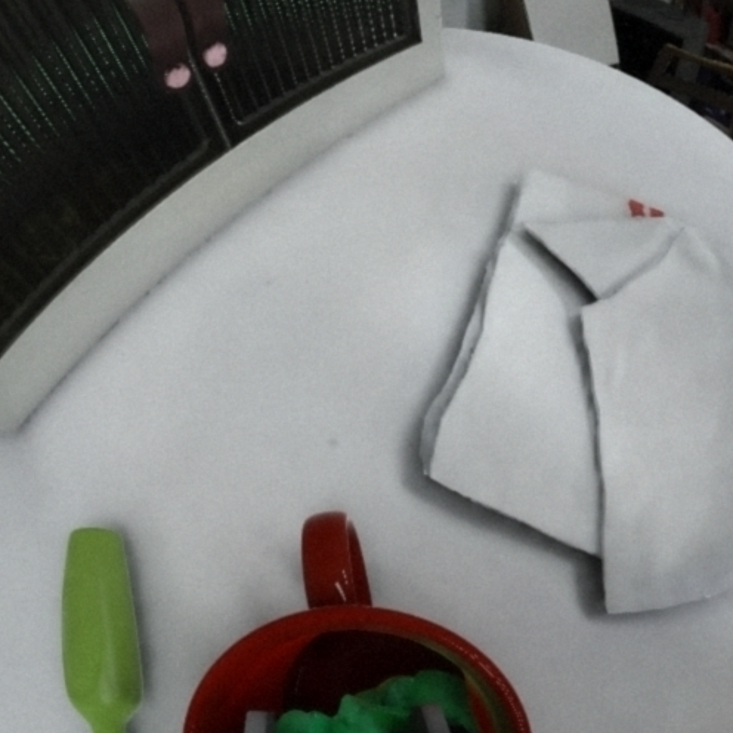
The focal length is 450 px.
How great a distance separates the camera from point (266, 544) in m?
0.183

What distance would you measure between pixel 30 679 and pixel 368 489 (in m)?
0.224

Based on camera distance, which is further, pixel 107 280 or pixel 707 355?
pixel 107 280

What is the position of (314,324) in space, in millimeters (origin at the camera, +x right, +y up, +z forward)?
(-28, 23, 236)

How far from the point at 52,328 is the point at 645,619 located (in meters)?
0.346

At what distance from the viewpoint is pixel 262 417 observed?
0.700 feet

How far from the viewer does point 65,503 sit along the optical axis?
202 mm

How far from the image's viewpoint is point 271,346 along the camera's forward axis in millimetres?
233

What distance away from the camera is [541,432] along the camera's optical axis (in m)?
0.180

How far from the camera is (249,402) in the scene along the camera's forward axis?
218 mm

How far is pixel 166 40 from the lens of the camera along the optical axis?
0.165 m

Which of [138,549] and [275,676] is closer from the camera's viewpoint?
[275,676]

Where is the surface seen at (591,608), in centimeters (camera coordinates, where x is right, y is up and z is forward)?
(9.9, -9.9, 15.4)

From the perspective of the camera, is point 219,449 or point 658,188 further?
point 658,188

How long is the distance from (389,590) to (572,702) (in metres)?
0.098

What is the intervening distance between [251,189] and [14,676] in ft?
1.140

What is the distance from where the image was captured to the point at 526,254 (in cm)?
21.9

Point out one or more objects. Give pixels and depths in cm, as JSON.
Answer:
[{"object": "white cloth", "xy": [634, 359], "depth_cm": 18.4}]
